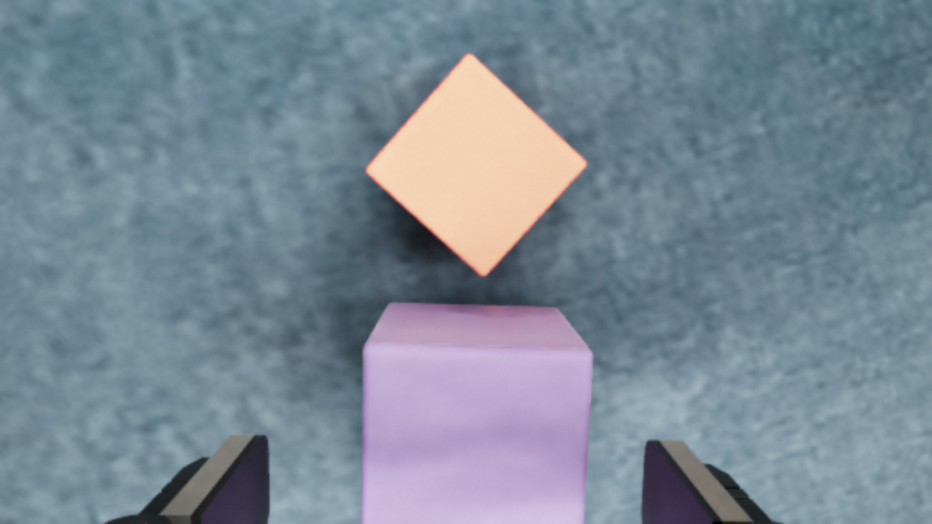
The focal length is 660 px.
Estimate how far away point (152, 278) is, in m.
0.19
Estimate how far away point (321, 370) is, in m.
0.20
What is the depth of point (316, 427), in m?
0.20
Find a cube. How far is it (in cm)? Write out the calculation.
Position in the image: (482, 188)
Endpoints: (415, 110), (536, 221)
Apparent size = sqrt((536 - 415)^2 + (221 - 110)^2) = 164 px
True size ≈ 3.8 cm
Distance from the camera = focal length * true size / apparent size = 660 * 3.8 / 164 = 15.3 cm
